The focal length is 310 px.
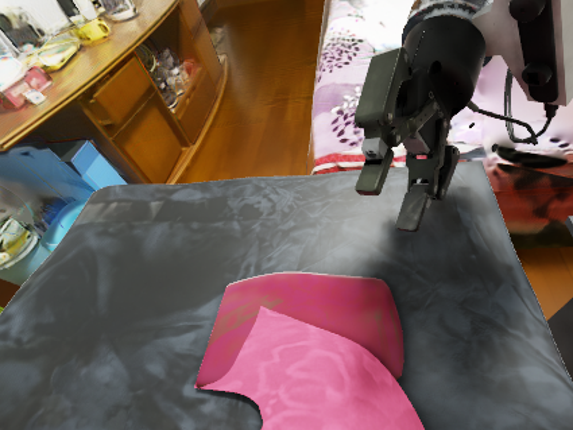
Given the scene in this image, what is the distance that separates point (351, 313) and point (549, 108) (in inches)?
11.64

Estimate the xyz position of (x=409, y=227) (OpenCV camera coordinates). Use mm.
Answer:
(114, 11, 268)

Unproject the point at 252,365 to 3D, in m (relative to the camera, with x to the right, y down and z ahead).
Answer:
(-0.035, 0.171, 0.344)

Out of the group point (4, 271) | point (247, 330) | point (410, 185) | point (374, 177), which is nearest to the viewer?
point (374, 177)

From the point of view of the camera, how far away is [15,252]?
1.377 metres

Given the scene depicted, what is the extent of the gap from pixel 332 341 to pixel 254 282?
0.136 m

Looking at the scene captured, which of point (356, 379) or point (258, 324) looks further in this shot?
point (258, 324)

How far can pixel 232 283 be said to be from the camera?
0.426 meters

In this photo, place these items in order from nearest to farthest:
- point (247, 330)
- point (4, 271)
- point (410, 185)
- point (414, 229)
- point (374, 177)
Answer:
1. point (374, 177)
2. point (414, 229)
3. point (410, 185)
4. point (247, 330)
5. point (4, 271)

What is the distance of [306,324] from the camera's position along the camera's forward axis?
0.358 m

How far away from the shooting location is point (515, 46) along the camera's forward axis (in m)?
0.242

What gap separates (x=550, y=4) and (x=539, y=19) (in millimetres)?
12

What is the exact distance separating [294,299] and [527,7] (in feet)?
1.139

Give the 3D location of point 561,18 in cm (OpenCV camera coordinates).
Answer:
(19.1, -13.6, 19.7)

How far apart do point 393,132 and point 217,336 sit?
0.306 meters

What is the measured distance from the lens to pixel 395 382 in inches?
11.35

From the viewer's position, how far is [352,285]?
37.9cm

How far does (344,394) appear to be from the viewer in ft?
0.965

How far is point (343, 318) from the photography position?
0.352 meters

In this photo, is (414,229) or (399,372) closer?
(414,229)

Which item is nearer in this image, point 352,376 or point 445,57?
point 445,57

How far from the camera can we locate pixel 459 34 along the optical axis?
0.244m

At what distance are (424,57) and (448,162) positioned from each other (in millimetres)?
101
